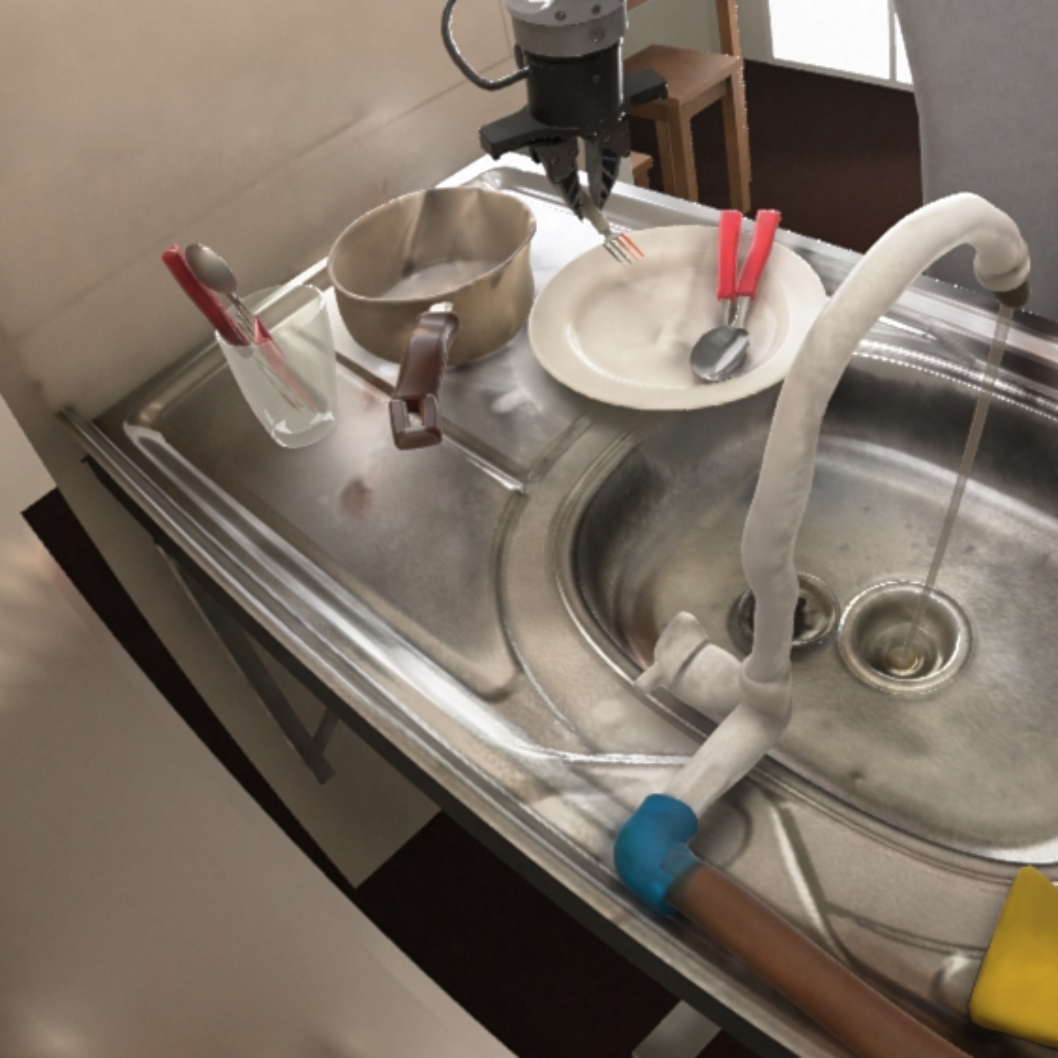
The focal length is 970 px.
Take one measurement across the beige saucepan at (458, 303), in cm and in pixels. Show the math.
Physical size ≈ 15.4 cm
Opposite edges: (360, 345), (532, 272)
Size in the image = sqrt((532 - 360)^2 + (345 - 272)^2) = 187 px
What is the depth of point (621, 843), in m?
0.420
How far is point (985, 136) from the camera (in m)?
0.657
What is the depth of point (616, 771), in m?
0.486
